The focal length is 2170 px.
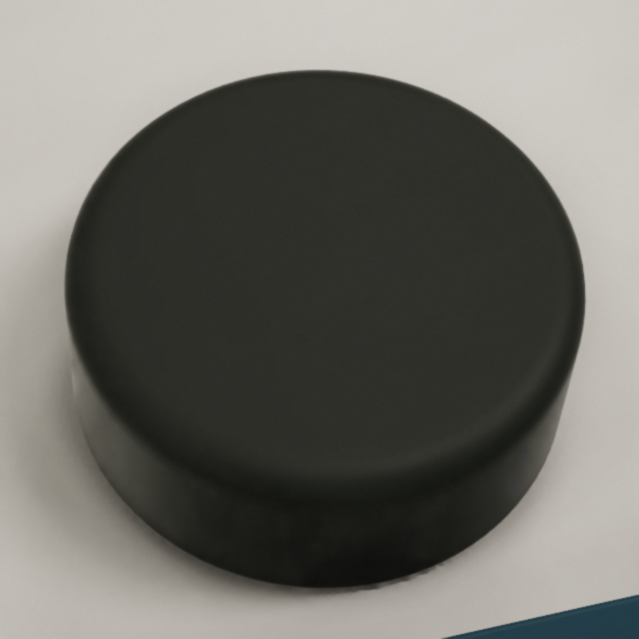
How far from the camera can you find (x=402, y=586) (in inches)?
20.47

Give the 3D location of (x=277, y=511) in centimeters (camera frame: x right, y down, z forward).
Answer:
(-0.9, 4.3, 48.5)

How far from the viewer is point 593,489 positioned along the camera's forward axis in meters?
0.537

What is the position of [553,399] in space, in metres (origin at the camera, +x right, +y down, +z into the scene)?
(0.054, 0.018, 0.499)

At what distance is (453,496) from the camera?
49.3cm

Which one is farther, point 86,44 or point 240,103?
point 86,44

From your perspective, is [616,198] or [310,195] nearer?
[310,195]

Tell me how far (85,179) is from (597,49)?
15.1 cm

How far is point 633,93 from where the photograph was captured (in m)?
0.607

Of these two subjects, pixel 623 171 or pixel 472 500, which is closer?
pixel 472 500

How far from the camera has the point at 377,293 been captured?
1.656 ft

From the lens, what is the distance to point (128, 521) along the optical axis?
52.6 centimetres

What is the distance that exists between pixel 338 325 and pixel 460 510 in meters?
0.051

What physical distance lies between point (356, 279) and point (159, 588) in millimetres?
88

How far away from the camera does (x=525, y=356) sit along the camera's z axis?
497mm

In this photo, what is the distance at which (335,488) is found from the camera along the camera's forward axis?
479 millimetres

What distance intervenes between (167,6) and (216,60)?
0.079 feet

